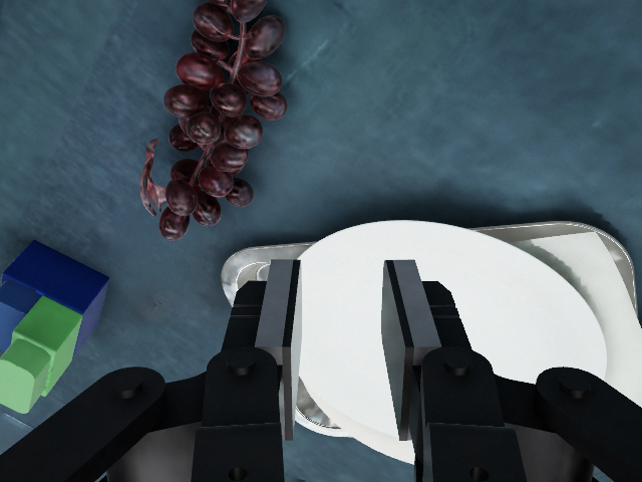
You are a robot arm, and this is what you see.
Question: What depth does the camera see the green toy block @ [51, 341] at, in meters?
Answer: 0.484 m

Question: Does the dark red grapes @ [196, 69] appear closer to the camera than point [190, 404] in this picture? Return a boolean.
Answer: False

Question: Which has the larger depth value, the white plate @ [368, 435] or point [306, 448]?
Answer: Point [306, 448]

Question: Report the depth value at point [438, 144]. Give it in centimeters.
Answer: 38.2 cm

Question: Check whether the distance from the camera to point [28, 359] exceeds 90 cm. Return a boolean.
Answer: False

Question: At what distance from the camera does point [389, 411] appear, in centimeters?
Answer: 50.6 cm

